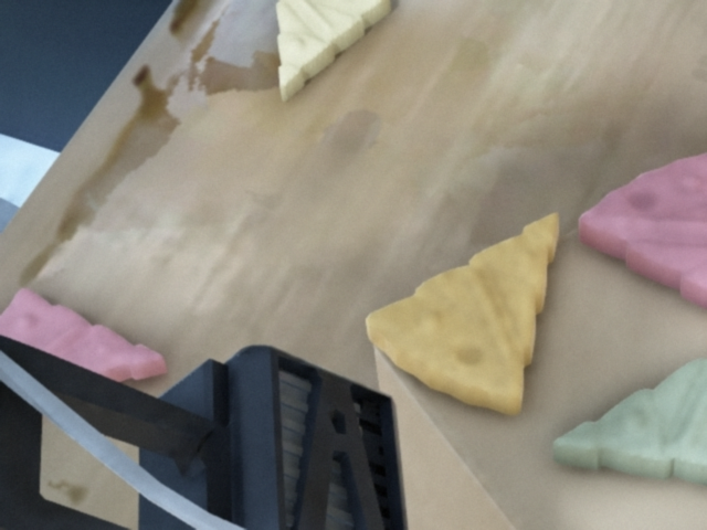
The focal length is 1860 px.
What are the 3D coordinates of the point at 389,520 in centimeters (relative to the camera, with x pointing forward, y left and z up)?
(30.7, -0.6, -4.2)

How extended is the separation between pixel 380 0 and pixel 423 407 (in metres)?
0.22

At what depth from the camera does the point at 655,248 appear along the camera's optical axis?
39.9cm

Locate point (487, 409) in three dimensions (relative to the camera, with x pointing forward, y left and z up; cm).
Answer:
(38.6, -2.8, -3.0)

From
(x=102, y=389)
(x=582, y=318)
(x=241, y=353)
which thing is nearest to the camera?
(x=102, y=389)

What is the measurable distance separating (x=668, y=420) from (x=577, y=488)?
0.02 metres

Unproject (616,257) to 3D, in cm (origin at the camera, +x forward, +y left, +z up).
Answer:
(40.8, -5.8, 0.2)

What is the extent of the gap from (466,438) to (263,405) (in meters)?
0.09

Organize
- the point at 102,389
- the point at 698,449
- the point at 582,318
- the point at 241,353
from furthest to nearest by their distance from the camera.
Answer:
the point at 582,318 → the point at 698,449 → the point at 241,353 → the point at 102,389

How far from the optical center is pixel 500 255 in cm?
40.1

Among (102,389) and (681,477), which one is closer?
(102,389)

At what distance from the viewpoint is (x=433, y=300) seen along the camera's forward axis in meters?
0.40

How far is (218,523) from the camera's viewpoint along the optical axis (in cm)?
25.1

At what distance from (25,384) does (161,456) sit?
59 millimetres

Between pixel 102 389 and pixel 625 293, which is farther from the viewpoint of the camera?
pixel 625 293

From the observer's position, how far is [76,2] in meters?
1.43

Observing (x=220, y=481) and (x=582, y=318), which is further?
(x=582, y=318)

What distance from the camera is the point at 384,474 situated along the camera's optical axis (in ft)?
1.03

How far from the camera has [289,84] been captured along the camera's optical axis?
565 mm

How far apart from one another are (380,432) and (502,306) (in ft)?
0.27

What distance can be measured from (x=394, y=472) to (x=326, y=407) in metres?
0.02

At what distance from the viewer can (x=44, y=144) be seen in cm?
159.8

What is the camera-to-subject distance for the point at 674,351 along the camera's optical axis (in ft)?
1.28
